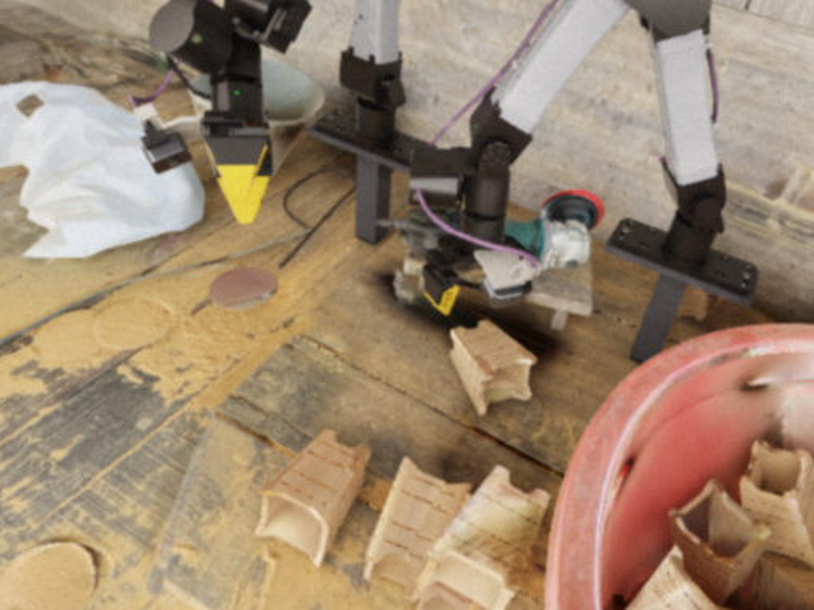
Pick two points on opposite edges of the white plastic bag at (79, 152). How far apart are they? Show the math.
Physical size ≈ 26.6 cm
Edges: (61, 84), (106, 249)
Apparent size = √((106 − 61)² + (249 − 84)²) = 171 px
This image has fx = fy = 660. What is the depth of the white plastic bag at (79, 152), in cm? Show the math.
Distance from the camera = focal length × physical size / apparent size = 660 × 26.6 / 171 = 102.7 cm
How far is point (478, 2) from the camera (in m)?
1.218
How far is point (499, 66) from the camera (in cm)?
125.4
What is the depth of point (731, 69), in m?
1.086
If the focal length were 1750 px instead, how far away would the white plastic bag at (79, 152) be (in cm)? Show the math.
Distance from the camera = focal length × physical size / apparent size = 1750 × 26.6 / 171 = 272.2 cm
